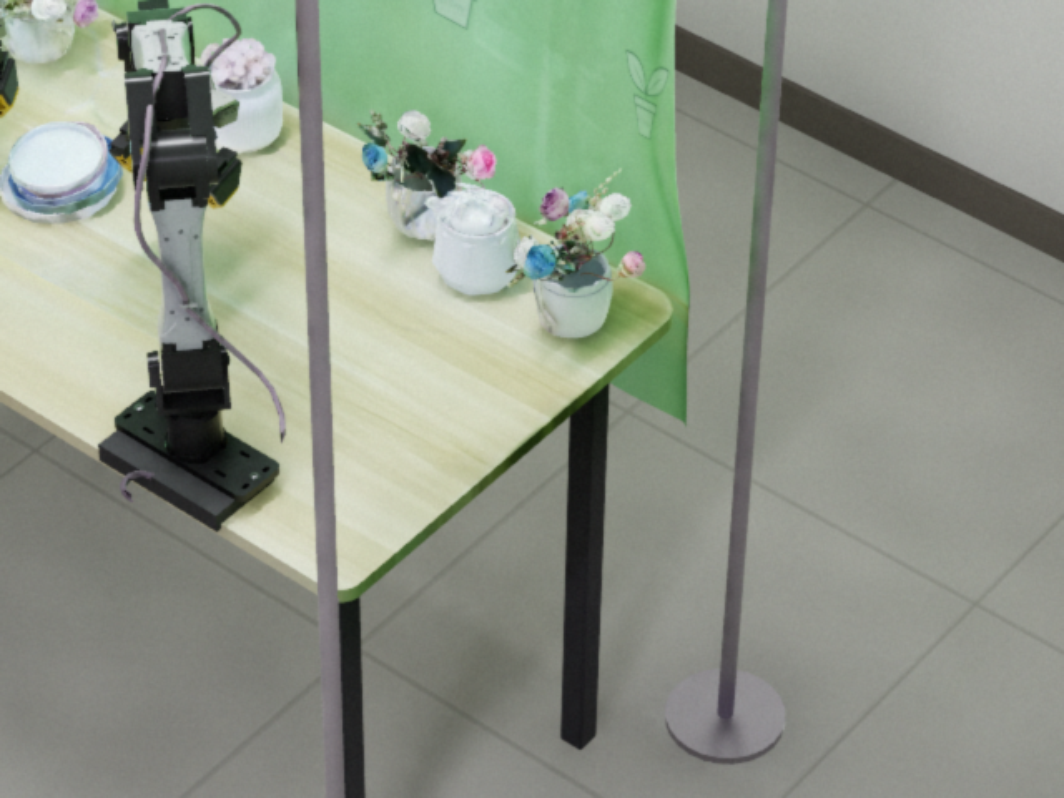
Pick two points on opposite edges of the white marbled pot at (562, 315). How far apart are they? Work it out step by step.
True size ≈ 16.1 cm
Edges: (570, 197), (600, 328)
Size in the image = √((600 - 570)² + (328 - 197)²) = 134 px
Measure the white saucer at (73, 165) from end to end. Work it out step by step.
True size ≈ 11.5 cm
Edges: (8, 157), (102, 157)
Size in the image = 102 - 8 = 94 px
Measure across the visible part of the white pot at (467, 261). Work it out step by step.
True size ≈ 13.2 cm
Edges: (467, 184), (482, 294)
Size in the image = √((482 - 467)² + (294 - 184)²) = 111 px
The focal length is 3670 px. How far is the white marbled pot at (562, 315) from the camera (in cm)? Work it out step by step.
Depth = focal length × true size / size in the image = 3670 × 16.1 / 134 = 440.9 cm
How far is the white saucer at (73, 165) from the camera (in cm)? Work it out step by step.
Depth = focal length × true size / size in the image = 3670 × 11.5 / 94 = 449.0 cm
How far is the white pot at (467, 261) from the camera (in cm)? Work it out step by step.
Depth = focal length × true size / size in the image = 3670 × 13.2 / 111 = 436.4 cm
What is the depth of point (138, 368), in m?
4.275
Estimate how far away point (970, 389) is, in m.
5.355
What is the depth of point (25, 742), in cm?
483.3
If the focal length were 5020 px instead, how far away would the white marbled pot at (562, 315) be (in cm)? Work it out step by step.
Depth = focal length × true size / size in the image = 5020 × 16.1 / 134 = 603.1 cm
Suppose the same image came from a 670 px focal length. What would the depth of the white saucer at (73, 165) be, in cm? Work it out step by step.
Depth = focal length × true size / size in the image = 670 × 11.5 / 94 = 82.0 cm
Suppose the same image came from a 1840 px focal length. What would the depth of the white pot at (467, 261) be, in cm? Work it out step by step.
Depth = focal length × true size / size in the image = 1840 × 13.2 / 111 = 218.8 cm
